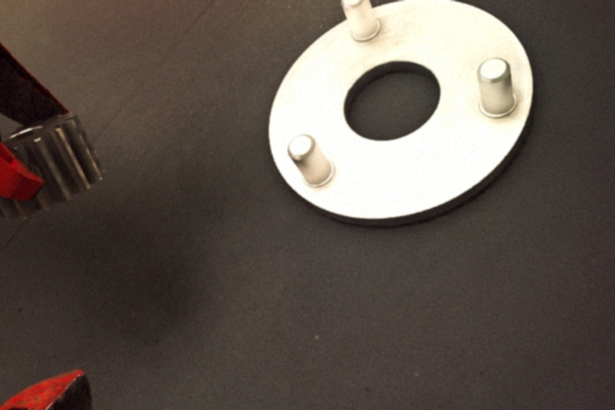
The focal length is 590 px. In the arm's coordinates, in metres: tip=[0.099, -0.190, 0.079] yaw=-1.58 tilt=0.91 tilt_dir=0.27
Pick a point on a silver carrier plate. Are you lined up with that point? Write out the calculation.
Silver carrier plate: pixel (310, 139)
Going straight down, the gripper lands: below the image
Offset right in the image ≈ -0.058 m
Offset up in the image ≈ 0.147 m
Image right, in the arm's axes = (cos(yaw), sin(yaw)) = (cos(-1.58), sin(-1.58)) = (-0.009, -1.000)
Image up, in the arm's axes = (-sin(yaw), cos(yaw)) = (1.000, -0.009)
Move = offset right × image right + offset up × image up = -0.058 × (-0.009, -1.000) + 0.147 × (1.000, -0.009) = (0.148, 0.057) m
Target = tip + move = (0.099, -0.190) + (0.148, 0.057) = (0.247, -0.133) m
Length of the move = √(0.148² + 0.057²) = 0.159 m
Lined up (within 0.02 m)? 0.159 ≥ 0.02, so no
